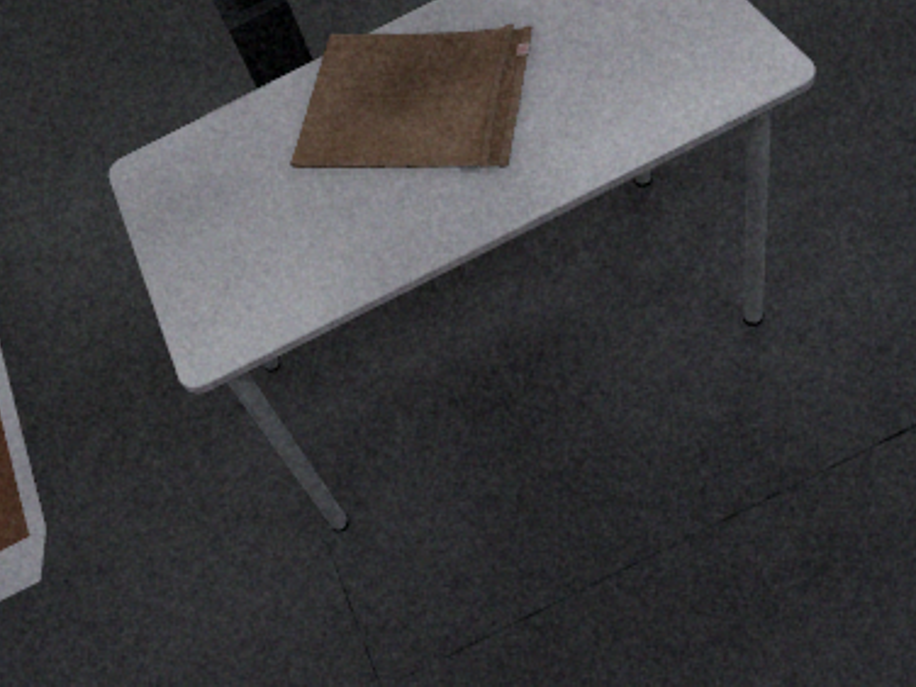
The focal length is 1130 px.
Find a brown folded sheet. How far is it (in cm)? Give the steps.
Location: (454, 101)
Edges: (312, 96), (521, 96)
Apparent span = 521 - 312 = 209 px
Physical span ≈ 40.6 cm
Distance from the camera = focal length × physical span / apparent span = 1130 × 40.6 / 209 = 219.5 cm
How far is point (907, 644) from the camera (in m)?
2.091
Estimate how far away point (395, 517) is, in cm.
251.9
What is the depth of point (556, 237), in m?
2.818
